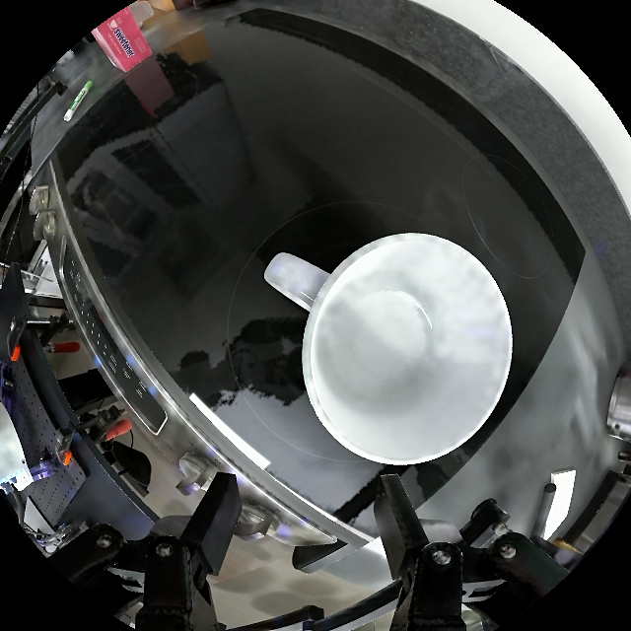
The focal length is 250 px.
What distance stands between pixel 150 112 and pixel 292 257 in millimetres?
335

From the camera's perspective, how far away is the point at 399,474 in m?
0.197

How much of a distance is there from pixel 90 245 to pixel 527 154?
61.2 centimetres

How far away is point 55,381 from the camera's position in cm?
23.6

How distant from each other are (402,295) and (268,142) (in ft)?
0.646

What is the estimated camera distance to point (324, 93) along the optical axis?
0.212m

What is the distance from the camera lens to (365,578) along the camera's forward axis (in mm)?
195

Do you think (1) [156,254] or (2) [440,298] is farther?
(1) [156,254]

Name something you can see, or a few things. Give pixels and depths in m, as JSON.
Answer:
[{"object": "stove knob", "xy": [193, 476], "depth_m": 0.187}]

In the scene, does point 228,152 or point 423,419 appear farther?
point 228,152

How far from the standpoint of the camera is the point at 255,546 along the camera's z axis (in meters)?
1.058

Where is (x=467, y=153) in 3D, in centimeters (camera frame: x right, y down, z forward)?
(18.1, -19.3, 21.4)

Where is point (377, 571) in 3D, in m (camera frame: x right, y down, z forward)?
(0.081, 0.335, 0.196)

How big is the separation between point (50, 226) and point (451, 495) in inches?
25.18

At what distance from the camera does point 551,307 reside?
20.9 cm

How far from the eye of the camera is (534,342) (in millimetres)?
207

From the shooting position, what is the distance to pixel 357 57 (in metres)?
0.217

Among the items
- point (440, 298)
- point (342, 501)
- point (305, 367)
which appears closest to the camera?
point (305, 367)
